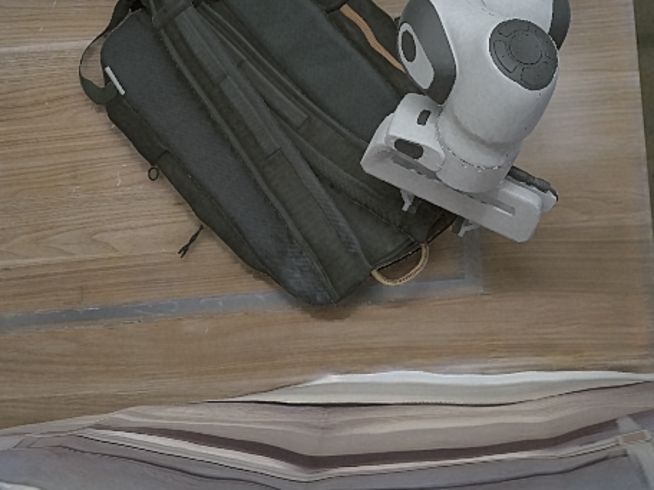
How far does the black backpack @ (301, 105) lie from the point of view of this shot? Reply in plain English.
The black backpack @ (301, 105) is at a depth of 4.4 ft.
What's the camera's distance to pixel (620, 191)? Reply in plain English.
In camera coordinates, pixel (620, 191) has a depth of 4.5 ft.
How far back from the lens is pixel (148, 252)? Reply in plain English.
Looking through the camera, pixel (148, 252) is about 4.7 ft away.
